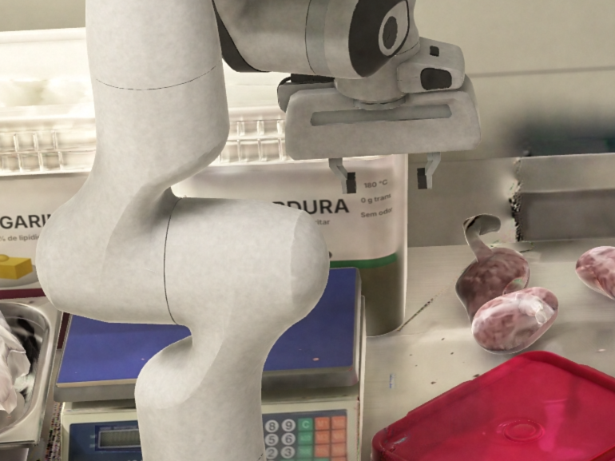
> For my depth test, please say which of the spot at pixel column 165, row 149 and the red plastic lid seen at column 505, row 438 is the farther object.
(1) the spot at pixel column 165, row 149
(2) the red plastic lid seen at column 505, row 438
2
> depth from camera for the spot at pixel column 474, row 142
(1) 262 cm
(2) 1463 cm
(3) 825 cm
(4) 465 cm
1
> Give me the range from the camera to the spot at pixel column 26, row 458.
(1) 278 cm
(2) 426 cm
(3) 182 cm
1
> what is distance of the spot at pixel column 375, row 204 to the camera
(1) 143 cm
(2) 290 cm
2
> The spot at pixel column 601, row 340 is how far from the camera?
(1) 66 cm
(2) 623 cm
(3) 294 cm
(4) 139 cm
3
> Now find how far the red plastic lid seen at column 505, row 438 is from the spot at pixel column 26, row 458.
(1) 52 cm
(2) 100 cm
1
